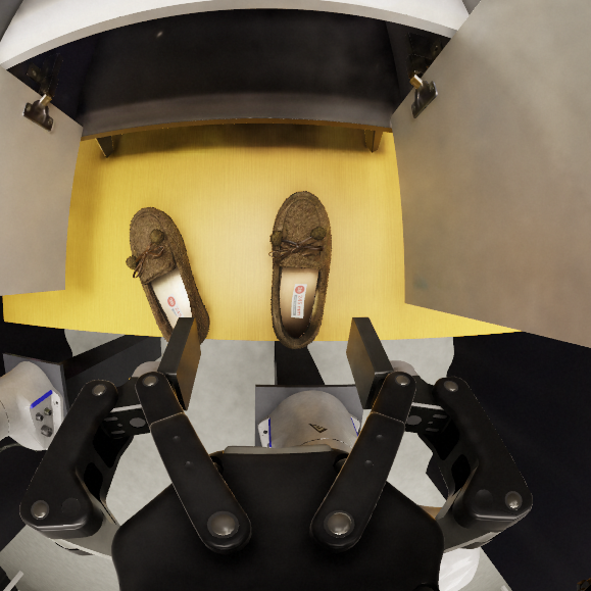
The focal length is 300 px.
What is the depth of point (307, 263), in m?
0.421
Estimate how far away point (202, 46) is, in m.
0.373
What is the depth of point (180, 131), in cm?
50.5
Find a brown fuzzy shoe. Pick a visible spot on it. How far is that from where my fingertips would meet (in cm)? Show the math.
Where the fingertips would meet: at (273, 327), depth: about 14.8 cm
Brown fuzzy shoe: at (292, 305), depth: about 48.0 cm
Ahead = object depth - fingertip depth = 48.0 - 14.8 = 33.2 cm
Right of the fingertips: about 3.5 cm
Down from the fingertips: about 1.3 cm
Total distance = sqrt(ahead^2 + right^2 + down^2) = sqrt(33.2^2 + 3.5^2 + 1.3^2) = 33.4 cm
